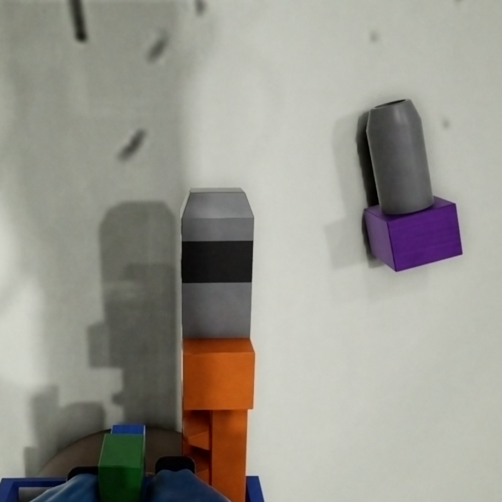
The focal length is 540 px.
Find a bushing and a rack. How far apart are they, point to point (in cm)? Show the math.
Bushing: pixel (397, 229), depth ≈ 15.6 cm
Rack: pixel (228, 262), depth ≈ 13.6 cm
Gap in the image plane ≈ 5.2 cm
Depth gap = 15.6 - 13.6 = 2.0 cm
Distance = sqrt(gap in the image plane^2 + depth gap^2) = sqrt(5.2^2 + 2.0^2) = 5.6 cm
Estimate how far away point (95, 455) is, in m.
0.184
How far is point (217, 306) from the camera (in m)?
0.139
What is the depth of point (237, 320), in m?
0.140
